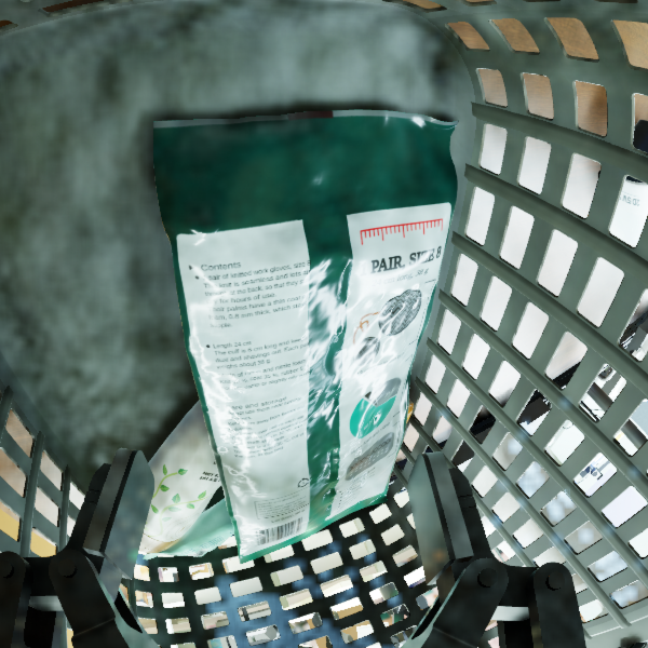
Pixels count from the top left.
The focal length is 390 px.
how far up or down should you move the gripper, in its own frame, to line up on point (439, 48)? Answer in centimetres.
12.6 cm up
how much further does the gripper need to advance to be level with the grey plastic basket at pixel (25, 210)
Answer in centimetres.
about 4.6 cm
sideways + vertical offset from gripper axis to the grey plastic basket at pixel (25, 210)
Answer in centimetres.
9.8 cm left / 7.0 cm up
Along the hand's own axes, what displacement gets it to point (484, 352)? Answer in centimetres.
19.2 cm right / 12.4 cm down / 19.7 cm forward
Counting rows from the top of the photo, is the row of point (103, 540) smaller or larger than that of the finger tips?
larger
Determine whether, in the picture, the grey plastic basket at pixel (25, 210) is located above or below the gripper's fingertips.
above
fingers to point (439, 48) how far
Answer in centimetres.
about 16.8 cm
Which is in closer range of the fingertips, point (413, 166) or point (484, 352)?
point (413, 166)
